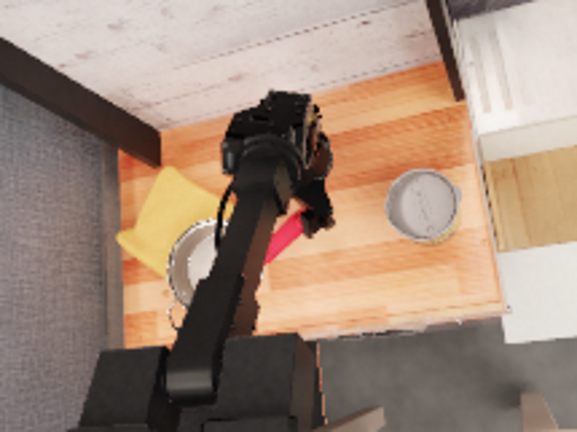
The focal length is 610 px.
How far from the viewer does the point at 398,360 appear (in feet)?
4.283

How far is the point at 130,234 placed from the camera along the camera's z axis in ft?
2.314

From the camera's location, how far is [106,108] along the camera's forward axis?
2.077 feet

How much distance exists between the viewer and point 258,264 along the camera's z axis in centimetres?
34.9

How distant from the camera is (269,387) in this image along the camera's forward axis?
0.842 ft

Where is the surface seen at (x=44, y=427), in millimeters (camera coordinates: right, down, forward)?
(-222, 194, 575)

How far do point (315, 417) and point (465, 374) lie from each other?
0.324 m

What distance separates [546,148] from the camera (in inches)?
26.65

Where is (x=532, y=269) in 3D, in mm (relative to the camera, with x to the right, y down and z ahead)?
(270, 59, 664)

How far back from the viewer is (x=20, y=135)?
2.006 ft

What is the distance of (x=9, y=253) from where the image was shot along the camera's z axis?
1.877ft

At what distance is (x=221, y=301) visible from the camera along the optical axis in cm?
30.3

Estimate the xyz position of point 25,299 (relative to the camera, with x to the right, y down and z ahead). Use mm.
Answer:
(-242, 77, 581)

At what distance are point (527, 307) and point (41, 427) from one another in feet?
1.645
